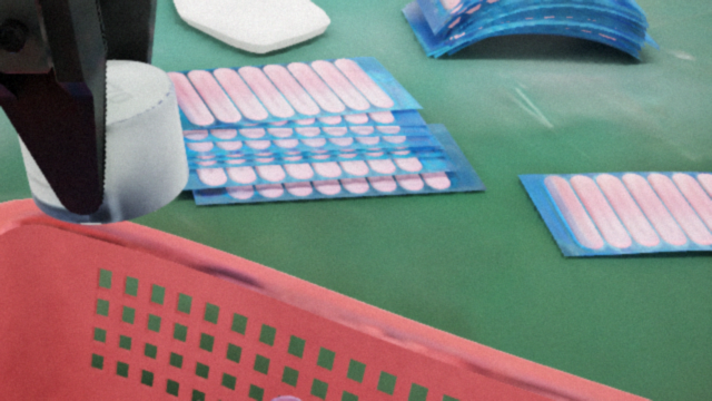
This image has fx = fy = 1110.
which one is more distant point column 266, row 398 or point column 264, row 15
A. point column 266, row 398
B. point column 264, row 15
B

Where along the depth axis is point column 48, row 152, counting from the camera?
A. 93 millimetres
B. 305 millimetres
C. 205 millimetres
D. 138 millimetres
C

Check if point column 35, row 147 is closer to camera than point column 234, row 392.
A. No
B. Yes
B

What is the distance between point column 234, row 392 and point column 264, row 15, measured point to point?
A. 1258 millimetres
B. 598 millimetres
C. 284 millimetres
C

